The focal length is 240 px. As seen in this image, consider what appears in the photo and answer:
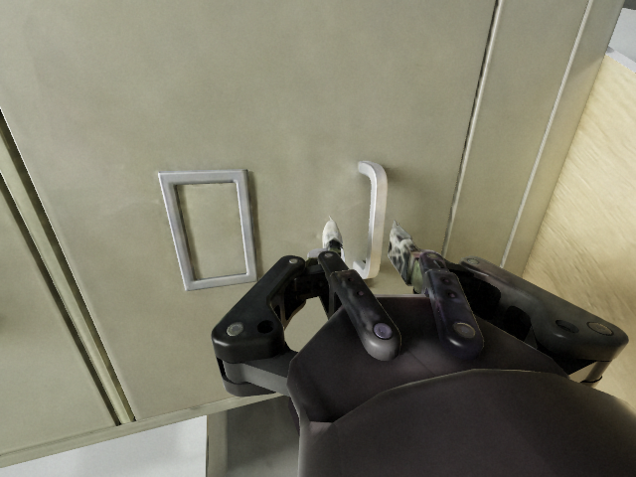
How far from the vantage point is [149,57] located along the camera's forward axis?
0.436 feet

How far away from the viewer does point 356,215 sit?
203mm

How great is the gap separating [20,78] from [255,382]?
7.47 inches

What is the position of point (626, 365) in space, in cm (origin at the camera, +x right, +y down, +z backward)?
(27.6, 11.3, -21.5)

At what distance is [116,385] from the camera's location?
0.202 metres

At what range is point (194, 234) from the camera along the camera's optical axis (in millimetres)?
173

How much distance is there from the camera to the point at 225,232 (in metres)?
0.178

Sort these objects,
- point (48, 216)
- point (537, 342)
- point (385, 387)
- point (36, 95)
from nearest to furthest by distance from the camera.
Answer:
point (385, 387) → point (537, 342) → point (36, 95) → point (48, 216)

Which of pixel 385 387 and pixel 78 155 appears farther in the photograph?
pixel 78 155

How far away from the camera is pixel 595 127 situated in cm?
21.9

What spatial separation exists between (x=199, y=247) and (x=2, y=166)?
0.355 ft

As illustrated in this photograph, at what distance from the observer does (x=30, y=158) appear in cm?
13.5

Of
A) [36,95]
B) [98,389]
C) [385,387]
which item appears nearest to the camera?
[385,387]

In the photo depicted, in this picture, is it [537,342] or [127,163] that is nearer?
[537,342]

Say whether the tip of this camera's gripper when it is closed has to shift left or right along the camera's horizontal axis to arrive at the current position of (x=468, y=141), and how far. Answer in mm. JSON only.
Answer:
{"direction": "right", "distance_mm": 96}

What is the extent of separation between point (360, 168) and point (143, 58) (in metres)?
0.147

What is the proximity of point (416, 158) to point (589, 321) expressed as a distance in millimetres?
150

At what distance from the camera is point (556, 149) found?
23.2 centimetres

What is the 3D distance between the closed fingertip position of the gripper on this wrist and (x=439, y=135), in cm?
10.1

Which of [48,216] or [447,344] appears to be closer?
[447,344]

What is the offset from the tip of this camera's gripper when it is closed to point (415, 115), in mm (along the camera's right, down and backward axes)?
(43, -85, -3)

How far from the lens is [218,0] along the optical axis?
0.132m

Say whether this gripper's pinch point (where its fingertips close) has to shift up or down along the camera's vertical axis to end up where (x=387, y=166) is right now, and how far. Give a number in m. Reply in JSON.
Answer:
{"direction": "up", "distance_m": 0.048}

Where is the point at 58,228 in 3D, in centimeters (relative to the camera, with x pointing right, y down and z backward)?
(-16.3, -0.7, -15.0)

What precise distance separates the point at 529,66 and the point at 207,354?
1.188 ft

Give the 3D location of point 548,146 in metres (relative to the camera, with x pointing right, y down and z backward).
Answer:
(0.218, -0.087, -0.228)

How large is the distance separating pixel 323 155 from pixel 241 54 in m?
0.077
